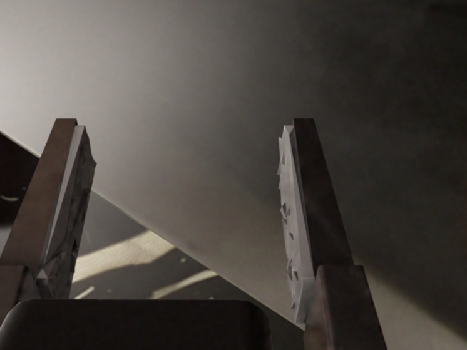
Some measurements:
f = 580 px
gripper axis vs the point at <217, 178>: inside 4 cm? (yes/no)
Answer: no
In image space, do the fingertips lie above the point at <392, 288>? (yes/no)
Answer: Yes.
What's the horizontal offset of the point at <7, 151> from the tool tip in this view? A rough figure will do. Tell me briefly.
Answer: Estimate: 12 cm to the left.
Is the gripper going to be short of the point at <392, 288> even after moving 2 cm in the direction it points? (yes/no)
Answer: yes
